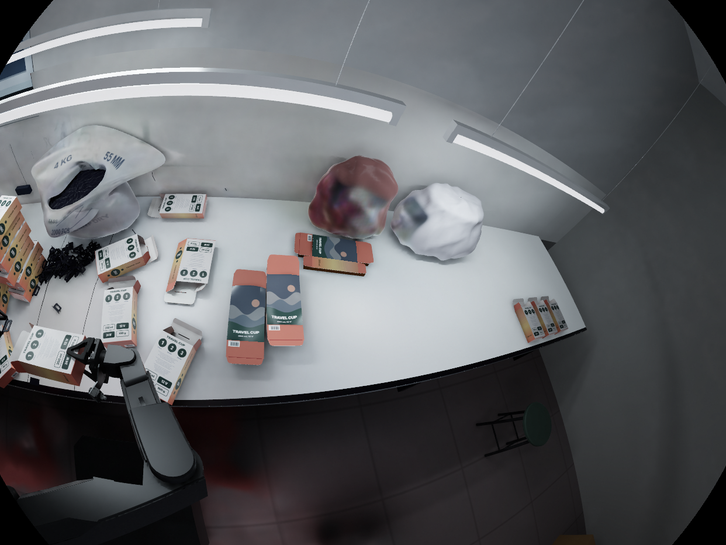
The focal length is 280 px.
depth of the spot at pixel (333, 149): 42.5 inches
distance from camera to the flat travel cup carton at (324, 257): 44.0 inches
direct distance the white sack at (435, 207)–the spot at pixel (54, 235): 58.4 inches
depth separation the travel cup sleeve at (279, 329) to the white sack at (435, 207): 12.5 inches
